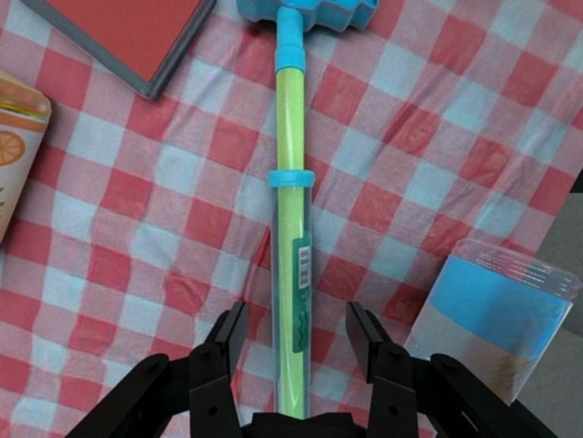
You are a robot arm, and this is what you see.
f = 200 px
- camera-to-long toy at pixel [294, 363] distance: 14.3 centimeters.
- estimated depth of point [233, 223]: 15.9 centimeters.
- point [165, 401] depth: 7.7 centimeters.
